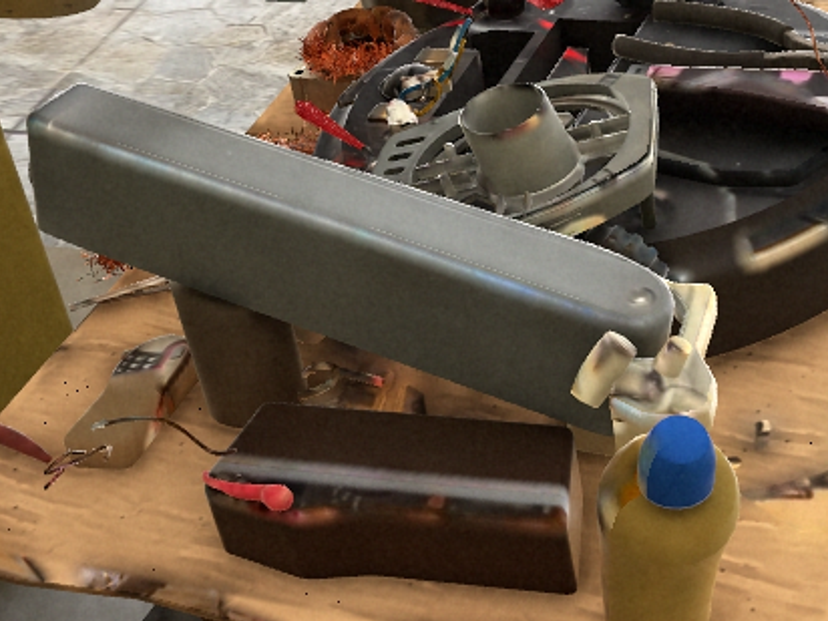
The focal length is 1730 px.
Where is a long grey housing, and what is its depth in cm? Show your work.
Pixel: (294, 236)
Edges: (310, 331), (367, 173)
Size in pixels = sqrt((367 - 310)**2 + (331 - 173)**2) = 168 px
Actual size ~ 8.1 cm
Distance = focal length * actual size / size in pixels = 1730 * 8.1 / 168 = 83.4 cm
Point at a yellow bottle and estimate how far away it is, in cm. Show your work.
Pixel: (644, 547)
Edges: (599, 548), (725, 548)
Size in pixels = 725 - 599 = 126 px
Actual size ~ 5.1 cm
Distance = focal length * actual size / size in pixels = 1730 * 5.1 / 126 = 70.0 cm
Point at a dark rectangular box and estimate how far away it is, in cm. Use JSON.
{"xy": [294, 503], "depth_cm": 77.7}
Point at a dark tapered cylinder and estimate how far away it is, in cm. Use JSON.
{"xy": [254, 368], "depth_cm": 86.7}
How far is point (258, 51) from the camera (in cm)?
241.1
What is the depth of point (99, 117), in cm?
85.7
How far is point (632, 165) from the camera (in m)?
0.832
